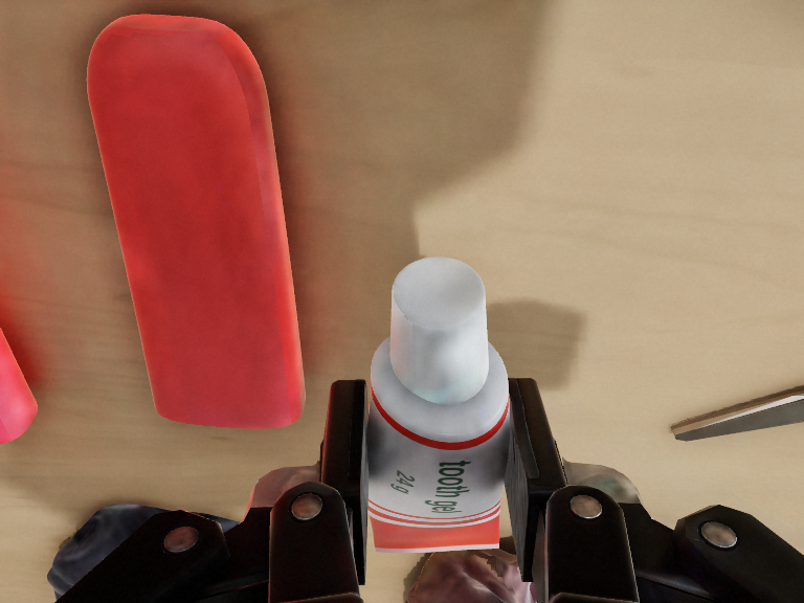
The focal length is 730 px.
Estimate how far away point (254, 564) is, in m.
0.109
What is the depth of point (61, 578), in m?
0.270
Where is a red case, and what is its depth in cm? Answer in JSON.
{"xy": [197, 243], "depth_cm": 16.5}
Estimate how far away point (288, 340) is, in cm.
18.7
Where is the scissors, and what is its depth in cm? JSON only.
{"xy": [787, 414], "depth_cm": 22.3}
